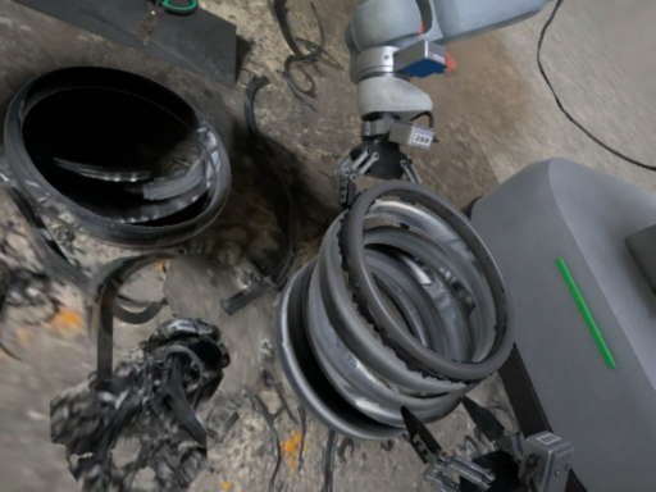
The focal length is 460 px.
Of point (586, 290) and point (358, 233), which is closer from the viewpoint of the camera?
point (358, 233)

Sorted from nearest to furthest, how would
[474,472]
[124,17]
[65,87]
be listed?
[474,472] → [65,87] → [124,17]

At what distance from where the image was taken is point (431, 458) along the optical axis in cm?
44.7

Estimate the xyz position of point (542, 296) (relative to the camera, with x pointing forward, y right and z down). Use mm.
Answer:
(681, 317, 75)

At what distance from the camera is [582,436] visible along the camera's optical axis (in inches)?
24.56

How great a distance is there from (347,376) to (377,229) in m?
0.20

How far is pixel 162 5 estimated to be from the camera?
76.2cm

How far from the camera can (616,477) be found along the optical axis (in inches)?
23.65

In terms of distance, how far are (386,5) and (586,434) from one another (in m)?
0.63

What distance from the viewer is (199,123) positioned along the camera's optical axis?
0.66 meters

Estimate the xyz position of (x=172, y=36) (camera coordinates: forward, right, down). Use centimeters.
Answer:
(75.5, -25.5, -34.3)

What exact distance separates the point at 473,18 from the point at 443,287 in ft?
1.23

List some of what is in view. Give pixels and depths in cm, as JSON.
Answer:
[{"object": "dark grey ring", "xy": [415, 359], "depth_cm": 45.5}, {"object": "green handled scissors", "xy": [151, 16], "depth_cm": 73.8}, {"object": "dark grey mat", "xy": [192, 39], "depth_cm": 78.2}, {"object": "round black container", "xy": [87, 73], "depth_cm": 59.0}]

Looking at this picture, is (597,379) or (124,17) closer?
(597,379)

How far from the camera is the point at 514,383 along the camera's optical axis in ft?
2.30

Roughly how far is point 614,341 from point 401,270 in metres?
0.29

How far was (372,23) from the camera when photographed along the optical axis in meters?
0.60

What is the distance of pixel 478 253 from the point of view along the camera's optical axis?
620 mm
